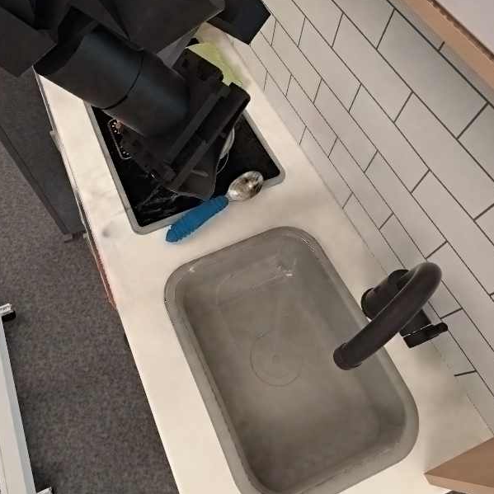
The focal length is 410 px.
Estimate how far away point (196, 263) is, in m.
0.439
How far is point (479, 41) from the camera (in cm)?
18.4
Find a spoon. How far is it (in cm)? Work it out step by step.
Position in the image: (241, 189)
Endpoints: (167, 241), (262, 175)
Span in pixels = √((262 − 167)² + (241 − 175)²) = 116 px
Physical span ≈ 13.3 cm
Distance = focal length × physical span / span in pixels = 410 × 13.3 / 116 = 47.0 cm
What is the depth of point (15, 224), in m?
1.244
